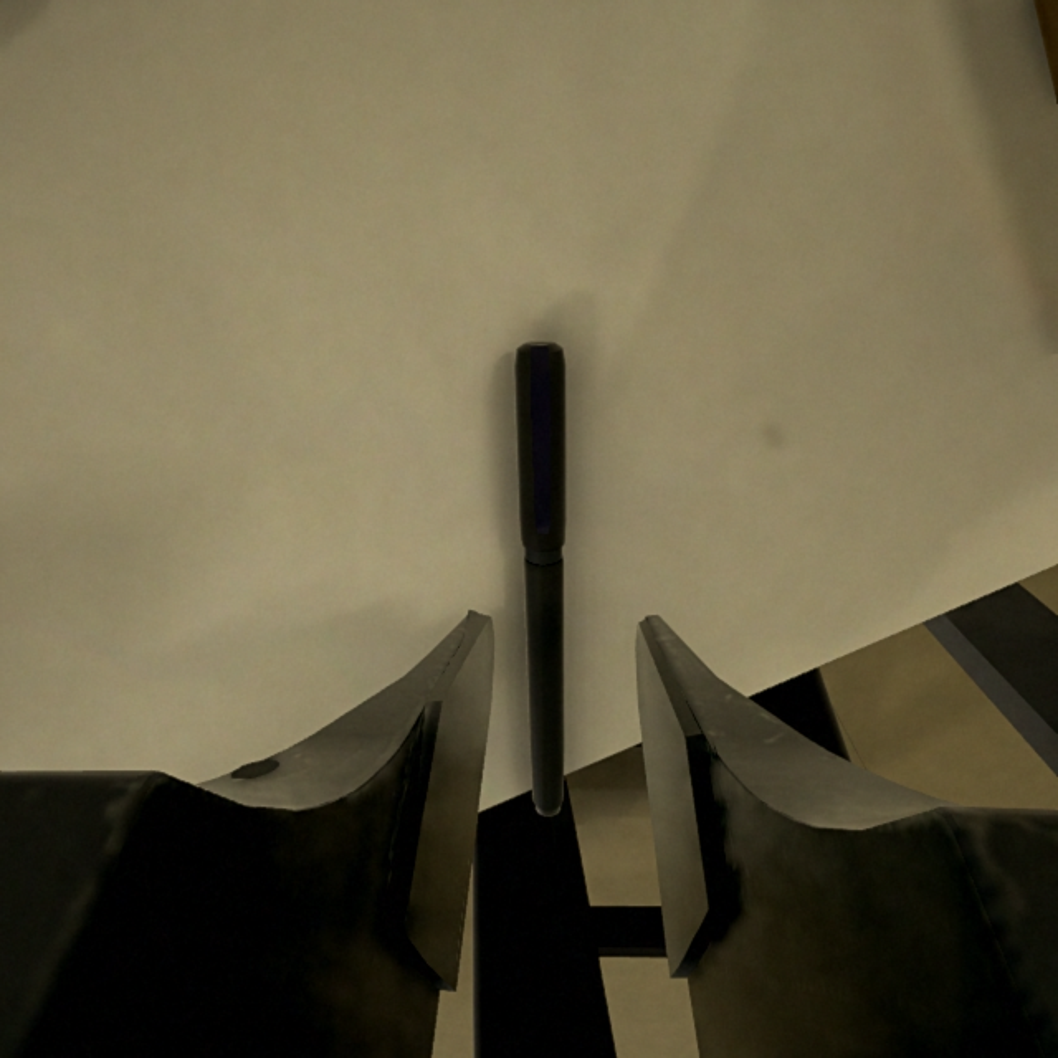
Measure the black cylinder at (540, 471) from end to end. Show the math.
Actual size ≈ 5.0 cm
Endpoints: (540, 340), (540, 551)
Size in pixels = 551 − 340 = 211 px
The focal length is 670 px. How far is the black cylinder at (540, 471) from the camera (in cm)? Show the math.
Depth = focal length × actual size / size in pixels = 670 × 5.0 / 211 = 15.9 cm
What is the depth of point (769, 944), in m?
0.062
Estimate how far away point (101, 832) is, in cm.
3.2
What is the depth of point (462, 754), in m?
0.111
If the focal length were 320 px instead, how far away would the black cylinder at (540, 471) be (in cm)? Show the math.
Depth = focal length × actual size / size in pixels = 320 × 5.0 / 211 = 7.6 cm
